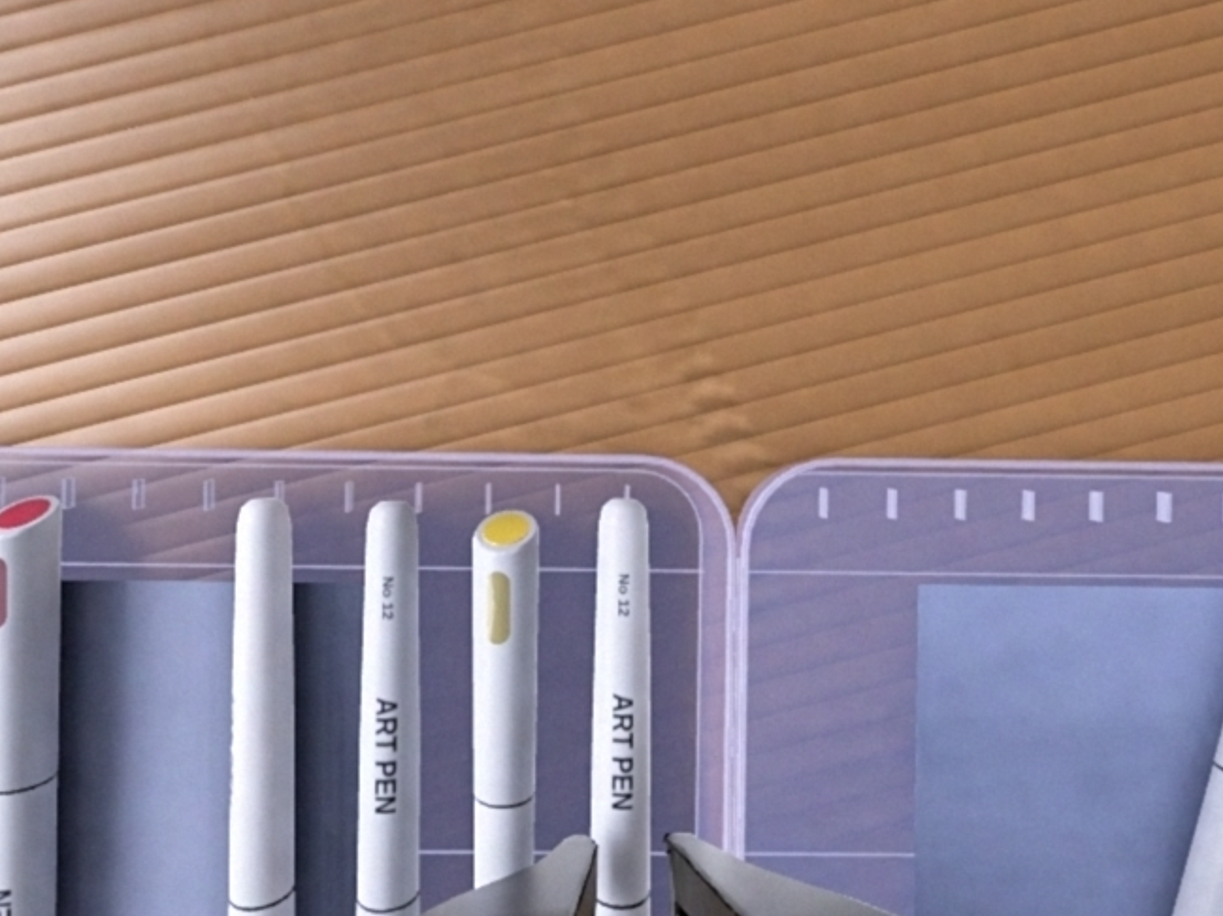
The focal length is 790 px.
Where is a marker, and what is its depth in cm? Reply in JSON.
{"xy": [613, 717], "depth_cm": 15.3}
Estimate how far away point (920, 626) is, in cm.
16.6
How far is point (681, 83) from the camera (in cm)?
16.7
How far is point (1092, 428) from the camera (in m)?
0.168
